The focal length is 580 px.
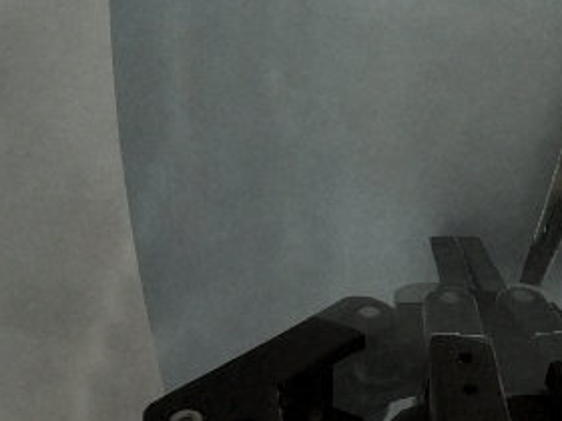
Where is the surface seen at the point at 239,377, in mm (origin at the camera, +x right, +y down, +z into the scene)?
(-7, 29, 97)

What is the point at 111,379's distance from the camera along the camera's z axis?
0.143 meters

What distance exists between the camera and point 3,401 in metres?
0.118

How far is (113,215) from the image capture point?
5.40 inches

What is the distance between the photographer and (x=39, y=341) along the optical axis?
125 mm

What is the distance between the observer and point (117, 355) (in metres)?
0.144

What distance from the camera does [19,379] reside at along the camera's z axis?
12.1 centimetres

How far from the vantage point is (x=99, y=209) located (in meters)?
0.134

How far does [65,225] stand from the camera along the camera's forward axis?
0.127 metres

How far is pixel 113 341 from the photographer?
0.466ft
